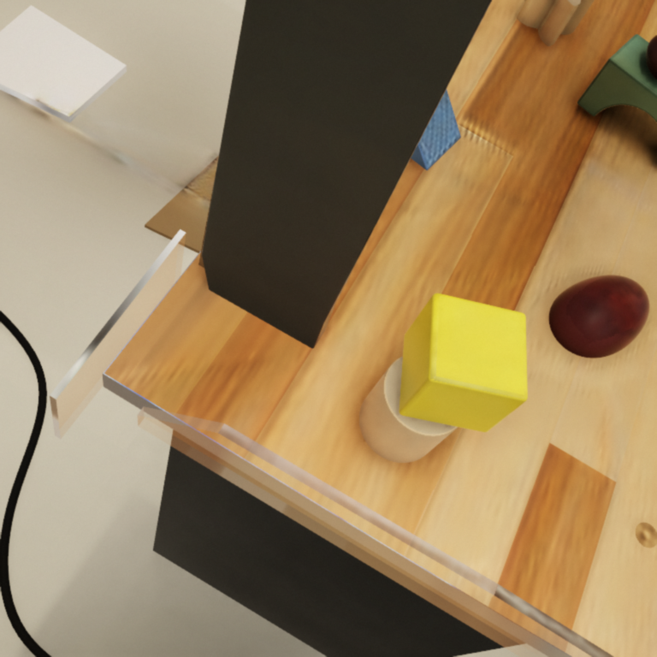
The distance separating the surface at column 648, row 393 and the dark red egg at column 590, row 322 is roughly 0.04 m.
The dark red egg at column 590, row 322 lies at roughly 0.28 m from the camera.
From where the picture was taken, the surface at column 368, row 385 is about 0.26 m away.
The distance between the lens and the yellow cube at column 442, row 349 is 0.20 m.
